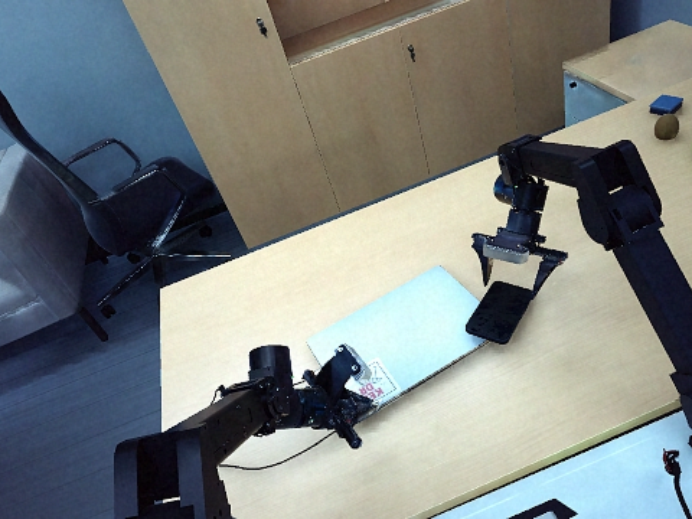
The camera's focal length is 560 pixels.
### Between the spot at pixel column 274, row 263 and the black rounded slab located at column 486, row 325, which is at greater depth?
spot at pixel column 274, row 263

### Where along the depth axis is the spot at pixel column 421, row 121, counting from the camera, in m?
2.60

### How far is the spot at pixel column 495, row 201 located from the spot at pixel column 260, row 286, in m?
0.59

